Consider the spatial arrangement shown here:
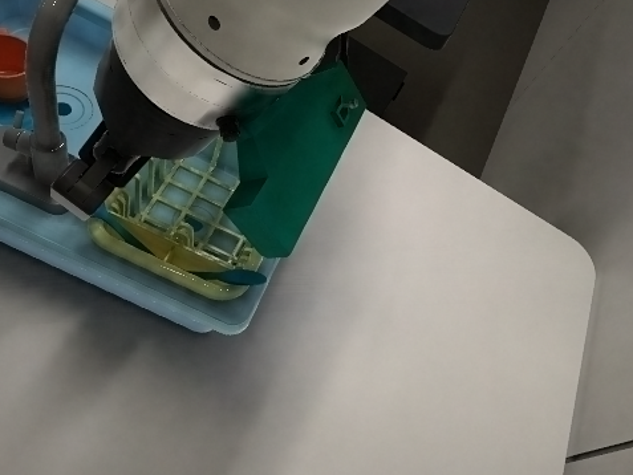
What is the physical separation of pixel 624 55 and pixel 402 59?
0.894 m

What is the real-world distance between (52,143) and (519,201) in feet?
3.571

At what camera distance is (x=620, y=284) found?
2.276ft

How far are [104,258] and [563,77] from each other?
146.9 cm

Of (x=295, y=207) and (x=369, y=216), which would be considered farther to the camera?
(x=369, y=216)

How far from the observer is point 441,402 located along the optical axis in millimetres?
579

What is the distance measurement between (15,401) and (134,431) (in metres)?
0.099

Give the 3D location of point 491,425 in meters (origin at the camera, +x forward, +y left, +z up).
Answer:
(0.585, -0.188, -0.202)

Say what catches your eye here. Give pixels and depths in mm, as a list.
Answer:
- blue utensil (250, 276): 448 mm
- yellow-green drying rack (177, 251): 464 mm

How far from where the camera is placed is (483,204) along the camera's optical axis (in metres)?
0.752

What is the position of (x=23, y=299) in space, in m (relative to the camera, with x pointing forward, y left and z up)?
(0.494, 0.264, -0.056)

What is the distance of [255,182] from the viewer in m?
0.283

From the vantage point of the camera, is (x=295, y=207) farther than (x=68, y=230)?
No

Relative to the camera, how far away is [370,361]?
57.6 centimetres

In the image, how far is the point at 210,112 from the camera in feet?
0.843

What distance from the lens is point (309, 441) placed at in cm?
51.3

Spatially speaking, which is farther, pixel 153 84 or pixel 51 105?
pixel 51 105

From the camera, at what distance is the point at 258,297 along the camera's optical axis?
1.524 ft
